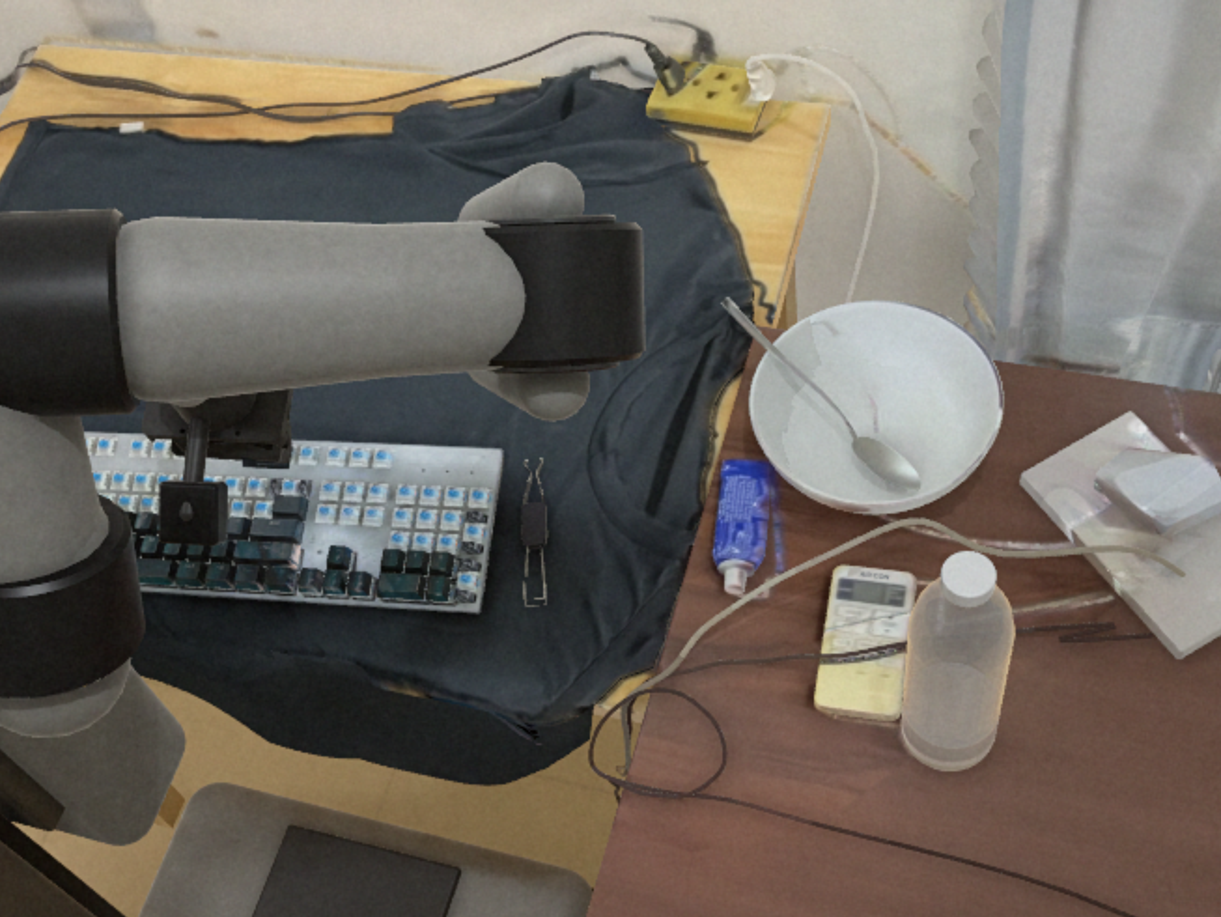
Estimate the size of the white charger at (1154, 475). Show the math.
True size: about 7.3 cm
Opposite edges: (1122, 451), (1209, 517)
Size in the image = sqrt((1209 - 1122)^2 + (517 - 451)^2) = 109 px
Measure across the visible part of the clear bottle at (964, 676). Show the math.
True size: about 5.9 cm
Opposite edges: (905, 669), (1006, 682)
Size in the image = sqrt((1006 - 905)^2 + (682 - 669)^2) = 102 px
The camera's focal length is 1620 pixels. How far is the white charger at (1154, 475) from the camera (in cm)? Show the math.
Distance = focal length * true size / size in the image = 1620 * 7.3 / 109 = 108.5 cm
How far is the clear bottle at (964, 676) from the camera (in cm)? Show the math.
Distance = focal length * true size / size in the image = 1620 * 5.9 / 102 = 93.7 cm
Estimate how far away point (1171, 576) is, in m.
1.096
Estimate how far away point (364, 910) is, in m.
1.667
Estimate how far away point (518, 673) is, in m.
1.172
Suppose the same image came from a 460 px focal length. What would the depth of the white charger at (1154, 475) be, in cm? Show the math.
Distance = focal length * true size / size in the image = 460 * 7.3 / 109 = 30.8 cm
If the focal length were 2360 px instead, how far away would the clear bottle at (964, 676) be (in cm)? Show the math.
Distance = focal length * true size / size in the image = 2360 * 5.9 / 102 = 136.5 cm
